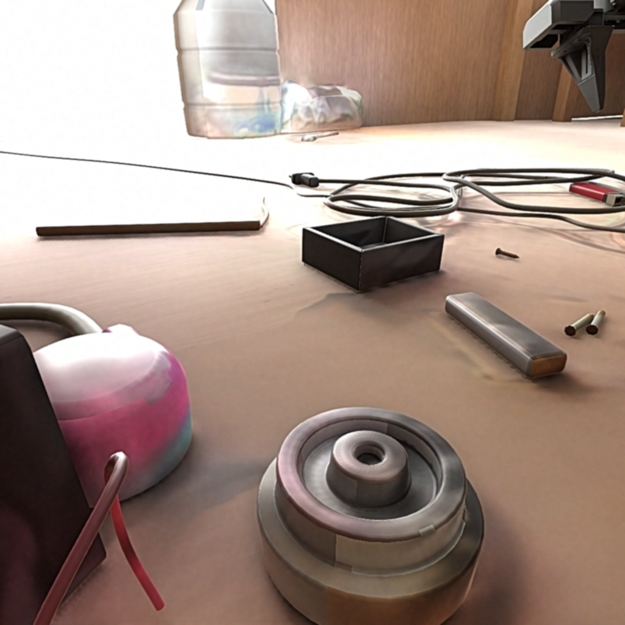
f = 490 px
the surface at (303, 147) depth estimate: 103.9 centimeters
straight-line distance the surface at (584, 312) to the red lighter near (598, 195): 33.1 centimeters
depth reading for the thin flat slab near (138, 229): 45.5 centimeters
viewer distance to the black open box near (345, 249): 32.3 centimeters
